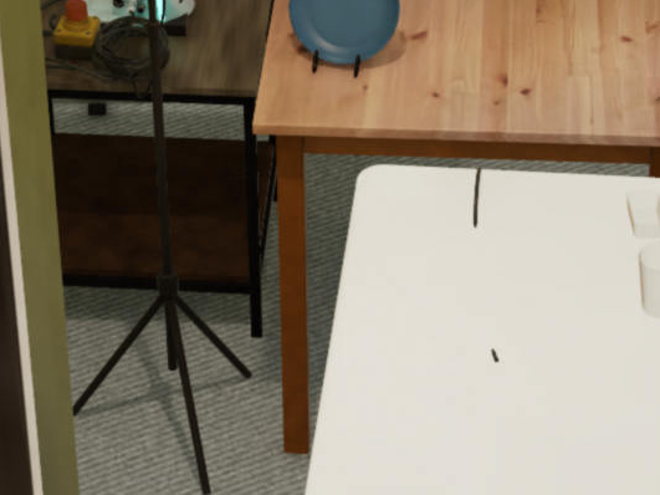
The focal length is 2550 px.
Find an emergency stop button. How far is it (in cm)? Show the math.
Pixel: (70, 34)
Edge pixels: (69, 59), (85, 1)
Apparent span = √((85 − 69)² + (59 − 1)²) = 60 px
Real span ≈ 11.4 cm
Distance from the camera = focal length × real span ÷ apparent span = 2550 × 11.4 ÷ 60 = 484.5 cm
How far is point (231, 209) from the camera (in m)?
5.086
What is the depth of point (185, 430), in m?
4.741
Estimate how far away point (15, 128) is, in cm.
382.9
